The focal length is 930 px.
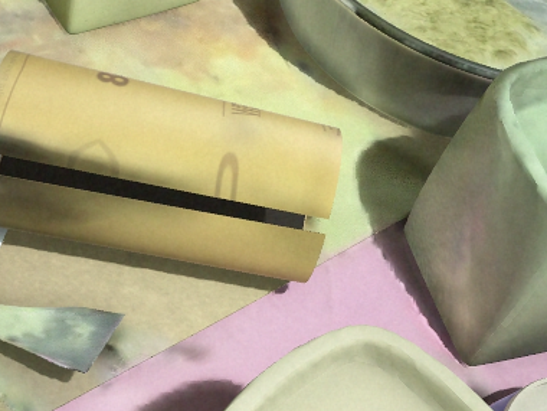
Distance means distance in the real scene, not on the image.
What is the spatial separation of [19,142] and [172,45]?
0.149 meters

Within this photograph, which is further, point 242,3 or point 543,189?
point 242,3

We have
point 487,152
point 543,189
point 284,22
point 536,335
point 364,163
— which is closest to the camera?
point 543,189

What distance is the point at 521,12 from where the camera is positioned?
55.2 cm

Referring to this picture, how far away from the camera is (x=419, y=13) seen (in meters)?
0.523

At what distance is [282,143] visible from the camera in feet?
1.176

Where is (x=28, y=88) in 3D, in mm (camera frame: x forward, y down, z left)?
(344, -44, 92)

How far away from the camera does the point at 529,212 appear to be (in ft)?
1.114

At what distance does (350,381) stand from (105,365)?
114mm

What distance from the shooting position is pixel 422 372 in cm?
27.4

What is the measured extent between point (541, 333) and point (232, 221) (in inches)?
5.34

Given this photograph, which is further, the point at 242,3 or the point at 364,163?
the point at 242,3

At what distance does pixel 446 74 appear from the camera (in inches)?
16.92

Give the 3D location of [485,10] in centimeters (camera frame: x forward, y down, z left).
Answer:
(54.0, -11.1, -12.1)

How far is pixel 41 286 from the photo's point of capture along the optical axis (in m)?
0.363

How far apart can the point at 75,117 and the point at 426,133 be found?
0.658 ft

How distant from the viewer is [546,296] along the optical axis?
13.90 inches
